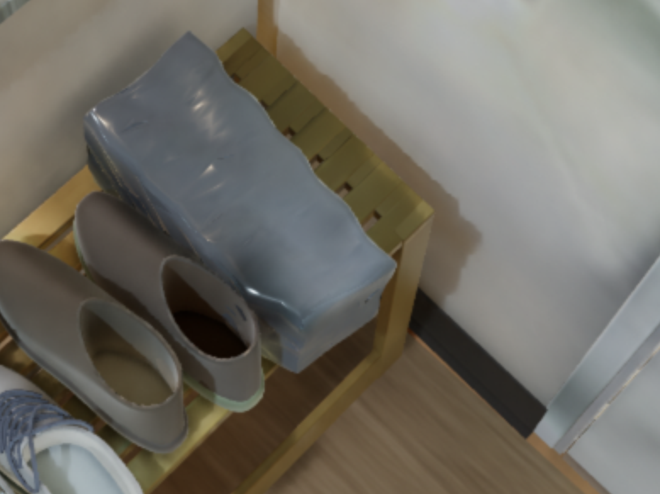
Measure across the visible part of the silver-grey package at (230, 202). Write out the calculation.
Actual size ≈ 29.1 cm
Edge pixels: (127, 86), (349, 335)
Apparent size = √((349 − 127)² + (335 − 86)²) = 334 px
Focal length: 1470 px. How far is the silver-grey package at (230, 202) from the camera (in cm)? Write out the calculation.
Distance = focal length × actual size / apparent size = 1470 × 29.1 / 334 = 128.1 cm
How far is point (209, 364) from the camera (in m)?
1.215
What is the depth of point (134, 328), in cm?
123.7
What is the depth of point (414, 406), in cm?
177.6
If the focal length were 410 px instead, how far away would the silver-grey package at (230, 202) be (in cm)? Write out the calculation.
Distance = focal length × actual size / apparent size = 410 × 29.1 / 334 = 35.7 cm
